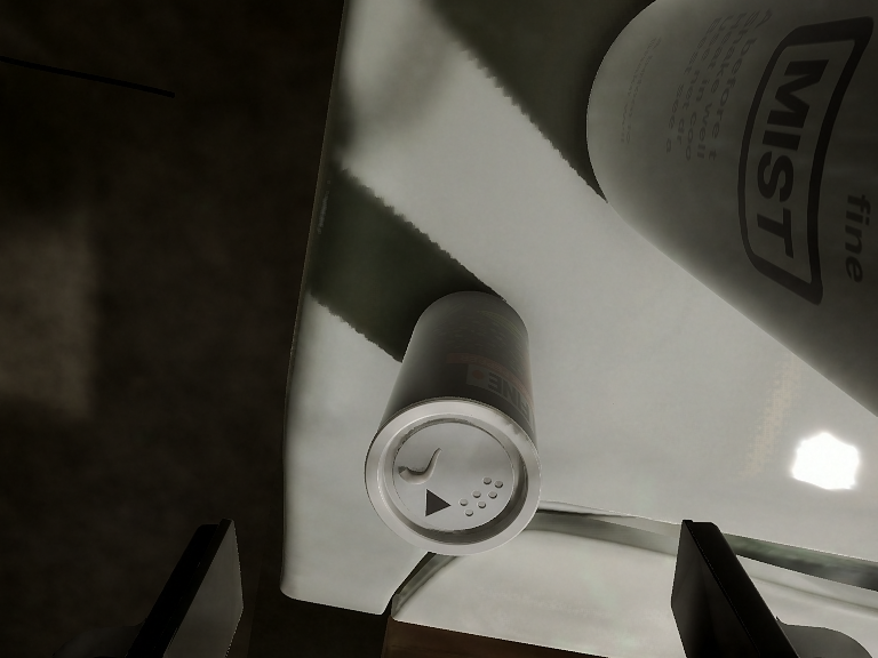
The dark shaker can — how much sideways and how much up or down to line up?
0.4 cm to the right / 1.3 cm up
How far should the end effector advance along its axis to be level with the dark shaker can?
1.5 cm
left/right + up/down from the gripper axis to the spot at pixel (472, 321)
0.7 cm to the right / 2.4 cm up
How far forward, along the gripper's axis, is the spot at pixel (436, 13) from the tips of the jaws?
10.4 cm
